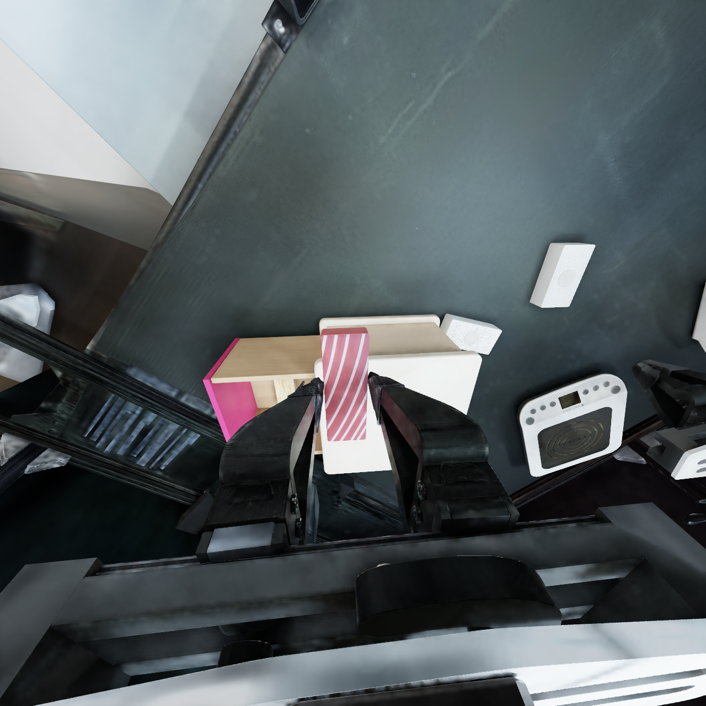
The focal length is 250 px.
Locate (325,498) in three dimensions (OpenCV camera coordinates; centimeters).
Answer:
(-4.6, 24.8, 42.5)

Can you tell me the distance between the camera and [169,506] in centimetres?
47.4

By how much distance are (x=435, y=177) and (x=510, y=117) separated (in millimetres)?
78

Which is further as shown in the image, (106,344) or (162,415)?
(162,415)

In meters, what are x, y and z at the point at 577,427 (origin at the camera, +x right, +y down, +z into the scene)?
(0.355, 0.117, 0.395)

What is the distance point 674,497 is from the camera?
1.292 feet

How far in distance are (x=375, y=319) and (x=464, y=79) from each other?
0.224m

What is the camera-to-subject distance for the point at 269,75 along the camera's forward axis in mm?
205

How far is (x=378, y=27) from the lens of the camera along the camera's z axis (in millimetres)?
196

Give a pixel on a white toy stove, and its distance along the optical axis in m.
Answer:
(581, 415), 0.383 m

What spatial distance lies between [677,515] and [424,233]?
57.5cm

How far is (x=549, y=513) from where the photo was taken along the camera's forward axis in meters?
0.492

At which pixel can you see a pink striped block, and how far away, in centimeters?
[349, 404], 14.6 centimeters

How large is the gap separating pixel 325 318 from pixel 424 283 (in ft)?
0.416

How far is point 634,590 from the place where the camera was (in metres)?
0.056

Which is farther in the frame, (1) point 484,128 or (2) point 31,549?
(2) point 31,549

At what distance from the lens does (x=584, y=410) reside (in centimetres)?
37.7

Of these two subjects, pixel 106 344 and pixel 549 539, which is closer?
pixel 549 539

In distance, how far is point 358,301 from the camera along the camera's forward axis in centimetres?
30.3
